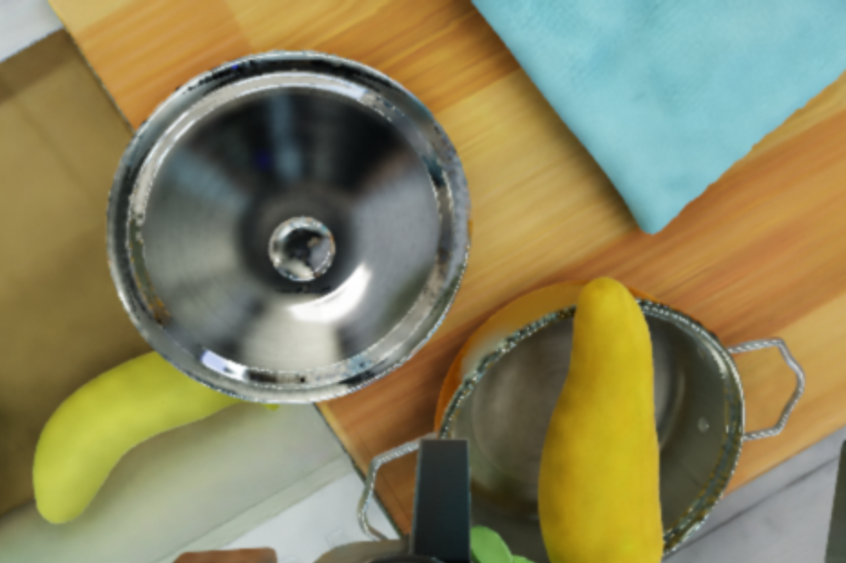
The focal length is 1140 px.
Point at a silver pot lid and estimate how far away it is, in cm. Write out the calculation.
Pixel: (312, 238)
Endpoints: (105, 226), (472, 226)
Size in the image = 472 - 105 = 367 px
True size ≈ 9.8 cm
Depth = focal length · true size / size in the image = 1140 · 9.8 / 367 = 30.4 cm
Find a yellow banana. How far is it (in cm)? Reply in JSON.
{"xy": [118, 422], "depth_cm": 39.4}
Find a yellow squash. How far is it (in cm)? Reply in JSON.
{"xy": [587, 442], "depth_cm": 31.3}
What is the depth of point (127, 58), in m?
0.280
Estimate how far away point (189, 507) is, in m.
0.381
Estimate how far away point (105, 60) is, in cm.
27.8
